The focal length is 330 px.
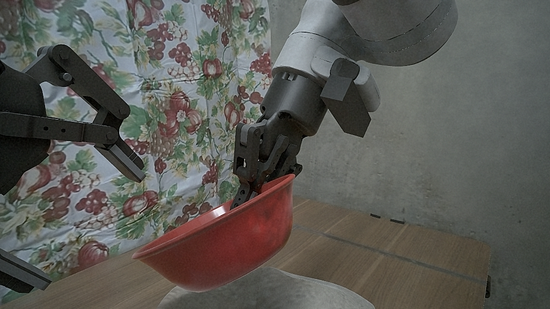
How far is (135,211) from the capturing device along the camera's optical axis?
82.2 cm

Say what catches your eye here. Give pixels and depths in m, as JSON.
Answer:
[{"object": "red bowl", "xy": [251, 241], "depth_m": 0.248}]

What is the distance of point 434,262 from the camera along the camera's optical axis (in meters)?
0.791

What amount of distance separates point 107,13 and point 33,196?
15.87 inches

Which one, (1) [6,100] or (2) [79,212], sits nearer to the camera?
(1) [6,100]

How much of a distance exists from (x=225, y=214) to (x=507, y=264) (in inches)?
37.43

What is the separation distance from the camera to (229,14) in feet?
3.255

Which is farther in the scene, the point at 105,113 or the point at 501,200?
the point at 501,200

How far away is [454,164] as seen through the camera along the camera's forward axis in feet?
2.994

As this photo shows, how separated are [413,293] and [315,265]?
0.212 metres

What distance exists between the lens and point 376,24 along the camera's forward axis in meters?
0.309

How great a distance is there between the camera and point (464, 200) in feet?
2.987

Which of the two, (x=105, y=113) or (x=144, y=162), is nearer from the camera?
(x=105, y=113)

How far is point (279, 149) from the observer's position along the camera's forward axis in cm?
36.3

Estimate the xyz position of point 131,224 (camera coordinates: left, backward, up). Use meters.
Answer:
(0.357, -0.816, -0.174)

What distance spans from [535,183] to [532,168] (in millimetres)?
40

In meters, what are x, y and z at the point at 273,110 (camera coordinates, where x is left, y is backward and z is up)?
(0.002, -0.359, 0.048)

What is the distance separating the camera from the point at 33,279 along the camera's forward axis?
200mm
